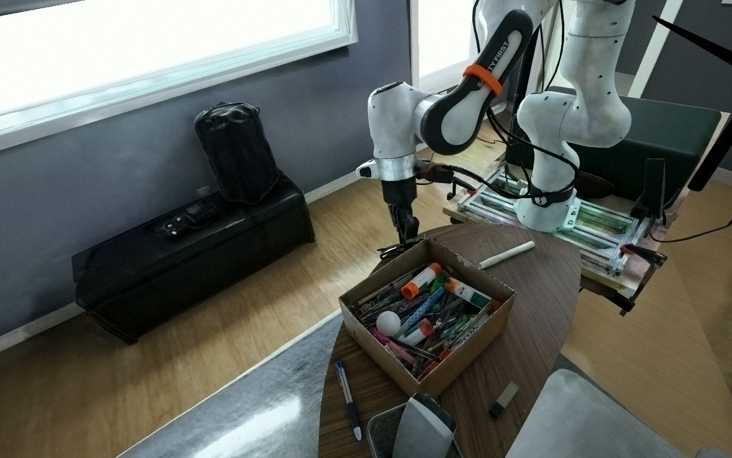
The distance separating the rucksack at (240, 167) and point (126, 335) is roughly 1.08 meters.
Point (126, 335) is at a depth of 1.77 meters.
The rucksack at (240, 167) has a depth from the camera of 1.74 meters.
Checking point (72, 421) against point (450, 235), the one with less depth is point (450, 235).
From the lens, point (418, 236) is about 0.84 meters away.
The vector from point (72, 421) to point (418, 236) has a length of 1.87 meters.
Seen from the camera, point (217, 278) lies at a depth of 1.94 meters.
